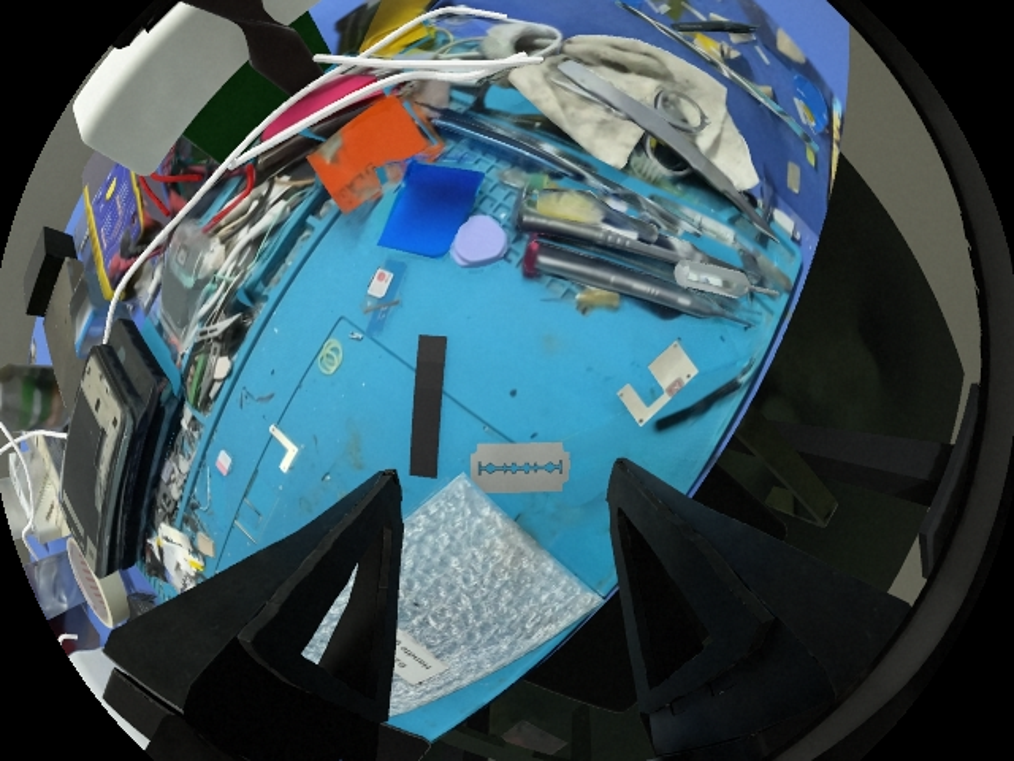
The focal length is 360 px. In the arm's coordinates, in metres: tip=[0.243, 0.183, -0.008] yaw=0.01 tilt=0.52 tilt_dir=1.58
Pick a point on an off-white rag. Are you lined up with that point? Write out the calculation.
Off-white rag: at (634, 78)
Going straight down, the gripper lands at: (504, 450)
Gap right in the picture ≈ 0.071 m
Gap up in the picture ≈ 0.172 m
Picture right, in the arm's axes = (cos(yaw), sin(yaw)) = (cos(0.01), sin(0.01)) = (1.000, 0.010)
Picture up, in the arm's axes = (-sin(yaw), cos(yaw)) = (-0.010, 1.000)
Move = gap right × picture right + gap up × picture up = 0.071 × (1.000, 0.010) + 0.172 × (-0.010, 1.000) = (0.069, 0.173) m
Target = tip + move = (0.243, 0.183) + (0.069, 0.173) = (0.312, 0.356) m
Distance to move = √(0.069² + 0.173²) = 0.186 m
Lined up (within 0.02 m)? 0.186 ≥ 0.02, so no
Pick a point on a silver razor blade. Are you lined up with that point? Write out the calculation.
Silver razor blade: at (518, 479)
Going straight down, the gripper lands at: (504, 450)
Gap right in the picture ≈ 0.006 m
Gap up in the picture ≈ -0.012 m
Picture right, in the arm's axes = (cos(yaw), sin(yaw)) = (cos(0.01), sin(0.01)) = (1.000, 0.010)
Picture up, in the arm's axes = (-sin(yaw), cos(yaw)) = (-0.010, 1.000)
Move = gap right × picture right + gap up × picture up = 0.006 × (1.000, 0.010) + (-0.012) × (-0.010, 1.000) = (0.006, -0.012) m
Target = tip + move = (0.243, 0.183) + (0.006, -0.012) = (0.249, 0.171) m
Distance to move = √(0.006² + (-0.012)²) = 0.013 m
Lined up (within 0.02 m)? 0.013 < 0.02, so yes
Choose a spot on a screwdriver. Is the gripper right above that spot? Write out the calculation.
Screwdriver: at (580, 265)
Going straight down, the gripper lands at: (504, 450)
Gap right in the picture ≈ 0.034 m
Gap up in the picture ≈ 0.074 m
Picture right, in the arm's axes = (cos(yaw), sin(yaw)) = (cos(0.01), sin(0.01)) = (1.000, 0.010)
Picture up, in the arm's axes = (-sin(yaw), cos(yaw)) = (-0.010, 1.000)
Move = gap right × picture right + gap up × picture up = 0.034 × (1.000, 0.010) + 0.074 × (-0.010, 1.000) = (0.033, 0.074) m
Target = tip + move = (0.243, 0.183) + (0.033, 0.074) = (0.276, 0.257) m
Distance to move = √(0.033² + 0.074²) = 0.081 m
Lined up (within 0.02 m)? 0.081 ≥ 0.02, so no
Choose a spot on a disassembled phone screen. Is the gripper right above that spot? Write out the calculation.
Disassembled phone screen: at (103, 398)
Going straight down, the gripper lands at: (504, 450)
Gap right in the picture ≈ -0.224 m
Gap up in the picture ≈ 0.029 m
Picture right, in the arm's axes = (cos(yaw), sin(yaw)) = (cos(0.01), sin(0.01)) = (1.000, 0.010)
Picture up, in the arm's axes = (-sin(yaw), cos(yaw)) = (-0.010, 1.000)
Move = gap right × picture right + gap up × picture up = -0.224 × (1.000, 0.010) + 0.029 × (-0.010, 1.000) = (-0.224, 0.027) m
Target = tip + move = (0.243, 0.183) + (-0.224, 0.027) = (0.019, 0.210) m
Distance to move = √((-0.224)² + 0.027²) = 0.226 m
Lined up (within 0.02 m)? 0.226 ≥ 0.02, so no
